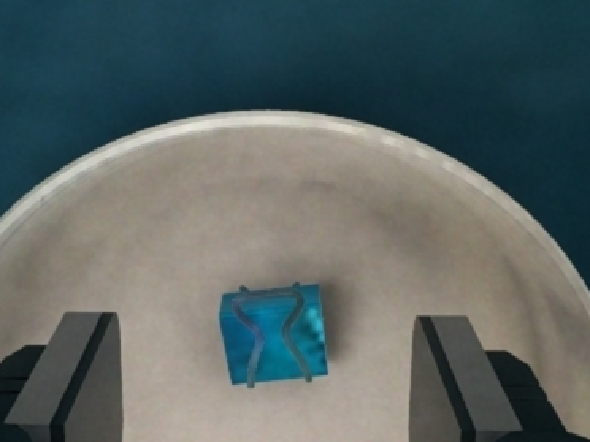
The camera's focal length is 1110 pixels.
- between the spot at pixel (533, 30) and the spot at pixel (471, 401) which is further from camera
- The spot at pixel (533, 30).
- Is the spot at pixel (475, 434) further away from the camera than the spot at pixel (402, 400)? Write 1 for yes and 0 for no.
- 0
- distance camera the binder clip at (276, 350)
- Around 222 mm.
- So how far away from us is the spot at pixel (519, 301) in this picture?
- Maybe 206 mm.
